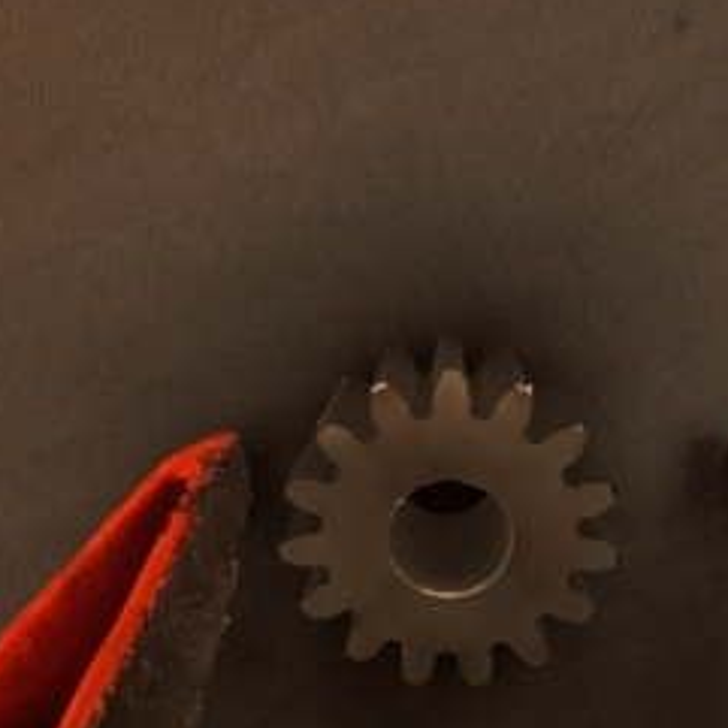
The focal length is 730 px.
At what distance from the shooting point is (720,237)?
0.337ft

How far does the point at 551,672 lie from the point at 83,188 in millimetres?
106

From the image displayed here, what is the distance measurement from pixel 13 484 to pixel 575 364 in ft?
0.299

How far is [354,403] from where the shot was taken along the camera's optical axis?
0.325 feet

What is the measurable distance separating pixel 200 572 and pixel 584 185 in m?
0.073

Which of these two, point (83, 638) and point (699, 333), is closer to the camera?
point (83, 638)

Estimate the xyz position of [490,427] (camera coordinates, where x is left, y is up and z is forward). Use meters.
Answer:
(-0.015, -0.008, 0.085)

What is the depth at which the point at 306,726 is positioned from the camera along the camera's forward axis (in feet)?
0.412

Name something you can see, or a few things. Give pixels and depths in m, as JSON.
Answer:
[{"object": "metal gear", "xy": [545, 551], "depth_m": 0.088}]

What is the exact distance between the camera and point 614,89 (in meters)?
0.100

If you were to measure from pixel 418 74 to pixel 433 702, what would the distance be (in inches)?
3.94

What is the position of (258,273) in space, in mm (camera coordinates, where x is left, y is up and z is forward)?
(15, 13, 110)

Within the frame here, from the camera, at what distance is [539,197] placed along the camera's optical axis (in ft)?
0.342

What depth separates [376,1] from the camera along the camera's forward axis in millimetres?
101

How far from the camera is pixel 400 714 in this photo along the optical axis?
12.3 cm

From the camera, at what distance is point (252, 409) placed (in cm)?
11.5
